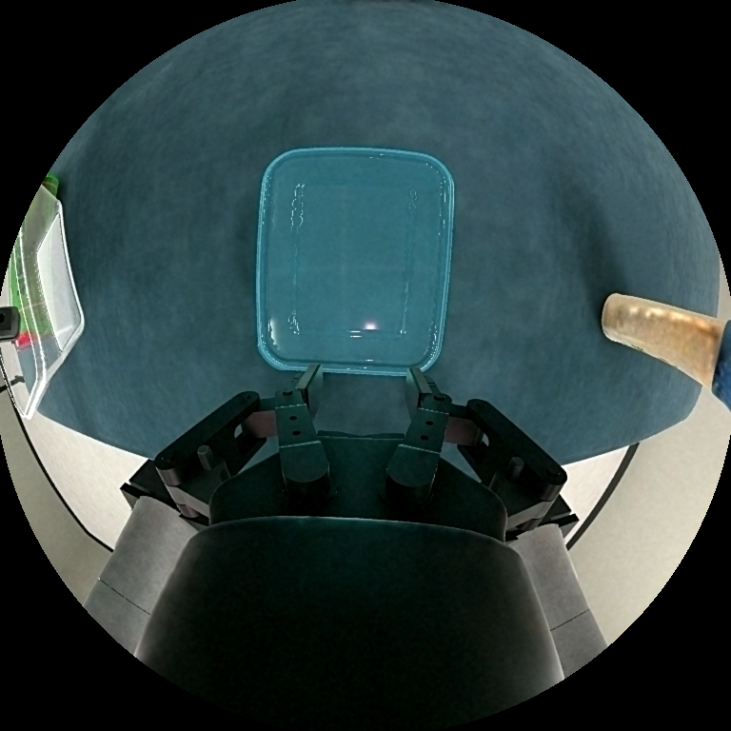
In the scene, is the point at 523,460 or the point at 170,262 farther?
the point at 170,262

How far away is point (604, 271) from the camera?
0.14m

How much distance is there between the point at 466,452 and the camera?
0.10m

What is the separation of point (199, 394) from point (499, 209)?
0.26 m

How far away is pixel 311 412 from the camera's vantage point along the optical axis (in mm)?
128

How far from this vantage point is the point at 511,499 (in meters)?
0.06

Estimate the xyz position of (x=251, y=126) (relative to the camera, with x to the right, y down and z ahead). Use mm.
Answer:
(-78, -164, 108)

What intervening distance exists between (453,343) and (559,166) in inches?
6.79

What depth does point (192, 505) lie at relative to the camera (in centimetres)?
6.2

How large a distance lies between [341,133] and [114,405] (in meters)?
0.33

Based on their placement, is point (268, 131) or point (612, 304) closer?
point (268, 131)

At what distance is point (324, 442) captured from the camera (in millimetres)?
82

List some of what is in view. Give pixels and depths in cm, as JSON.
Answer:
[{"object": "lid", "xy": [376, 280], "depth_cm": 14.1}, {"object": "cream sauce bottle", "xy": [629, 319], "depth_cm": 11.2}]

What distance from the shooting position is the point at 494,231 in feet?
0.45

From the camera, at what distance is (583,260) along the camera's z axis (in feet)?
0.45

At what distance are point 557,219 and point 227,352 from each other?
259 millimetres

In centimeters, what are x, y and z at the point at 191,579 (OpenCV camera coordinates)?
(-2.1, 2.6, 1.8)
